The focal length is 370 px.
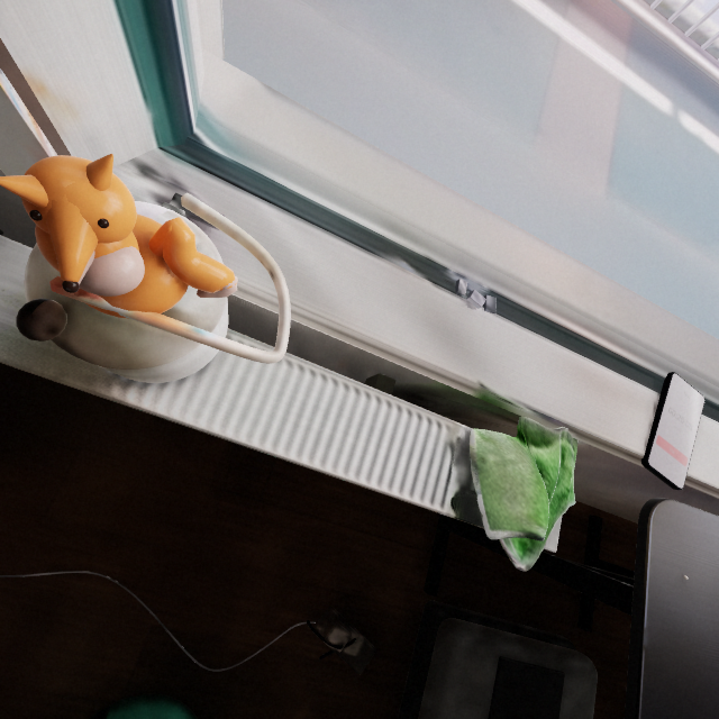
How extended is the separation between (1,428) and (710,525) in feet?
4.415

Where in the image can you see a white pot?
(133, 340)

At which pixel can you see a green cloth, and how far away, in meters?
(531,461), 0.410 meters

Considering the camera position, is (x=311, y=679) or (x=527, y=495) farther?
(x=311, y=679)

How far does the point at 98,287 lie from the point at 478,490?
377 mm

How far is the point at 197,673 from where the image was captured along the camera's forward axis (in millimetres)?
869

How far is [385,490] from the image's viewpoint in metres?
0.382

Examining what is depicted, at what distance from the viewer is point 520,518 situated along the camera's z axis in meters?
0.388

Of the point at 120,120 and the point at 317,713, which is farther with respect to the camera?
the point at 317,713

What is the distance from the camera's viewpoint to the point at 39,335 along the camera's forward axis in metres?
0.210

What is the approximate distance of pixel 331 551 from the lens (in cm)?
101.1

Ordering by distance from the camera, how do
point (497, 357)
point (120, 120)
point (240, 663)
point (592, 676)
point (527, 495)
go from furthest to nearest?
point (592, 676)
point (240, 663)
point (497, 357)
point (527, 495)
point (120, 120)

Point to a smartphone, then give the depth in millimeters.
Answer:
(679, 431), 517 millimeters

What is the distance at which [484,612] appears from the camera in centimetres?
111.0

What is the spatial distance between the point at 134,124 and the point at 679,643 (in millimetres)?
833

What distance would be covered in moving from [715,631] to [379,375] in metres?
0.548

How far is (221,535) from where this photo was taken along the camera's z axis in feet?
3.076

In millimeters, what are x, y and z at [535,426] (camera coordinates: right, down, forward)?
(203, 77, 428)

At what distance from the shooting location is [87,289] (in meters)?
0.174

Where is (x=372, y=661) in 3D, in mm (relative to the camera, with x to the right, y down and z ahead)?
(35, 807, 990)

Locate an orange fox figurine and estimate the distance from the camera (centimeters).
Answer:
(85,237), 15.9 centimeters
